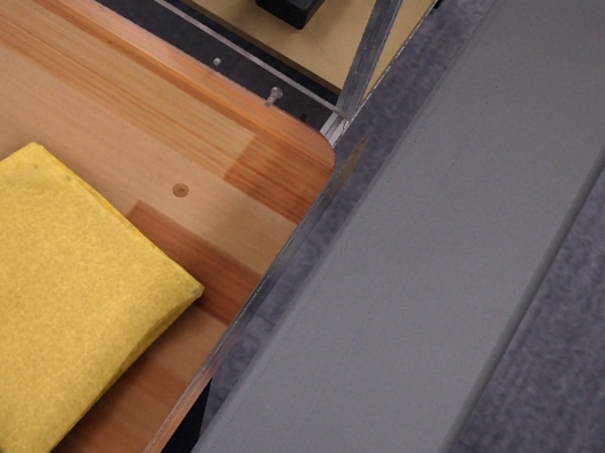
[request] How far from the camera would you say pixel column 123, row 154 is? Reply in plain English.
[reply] Roughly 519 millimeters.
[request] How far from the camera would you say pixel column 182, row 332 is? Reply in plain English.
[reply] Roughly 484 millimeters.
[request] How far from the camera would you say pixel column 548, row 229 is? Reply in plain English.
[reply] Roughly 259 millimeters.
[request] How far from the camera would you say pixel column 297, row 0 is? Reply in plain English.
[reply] Roughly 1188 millimeters.
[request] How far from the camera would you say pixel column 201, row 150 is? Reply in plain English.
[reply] Roughly 527 millimeters.
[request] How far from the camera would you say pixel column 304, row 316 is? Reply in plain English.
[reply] Roughly 238 millimeters.
